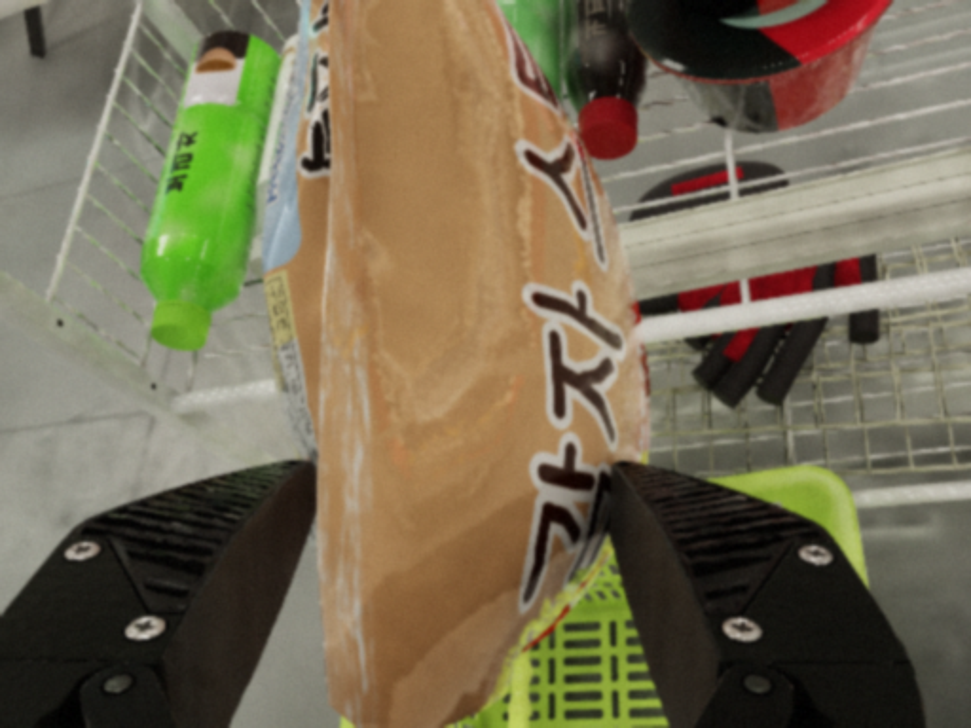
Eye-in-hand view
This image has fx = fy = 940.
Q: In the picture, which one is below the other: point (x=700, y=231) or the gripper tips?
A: In the picture, the gripper tips are below point (x=700, y=231).
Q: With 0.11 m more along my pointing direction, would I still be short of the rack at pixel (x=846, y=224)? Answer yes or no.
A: Yes.
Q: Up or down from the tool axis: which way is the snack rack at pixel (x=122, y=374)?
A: Move down.
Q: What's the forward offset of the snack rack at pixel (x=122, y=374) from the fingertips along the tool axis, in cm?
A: About 31.4 cm along the axis.
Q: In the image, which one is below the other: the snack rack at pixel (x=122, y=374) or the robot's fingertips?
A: The robot's fingertips appear below the snack rack at pixel (x=122, y=374) in the image.
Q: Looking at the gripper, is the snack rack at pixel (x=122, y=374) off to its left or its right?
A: Left, no doubt.
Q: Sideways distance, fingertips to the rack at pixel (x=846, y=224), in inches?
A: It's 6.9 in right.
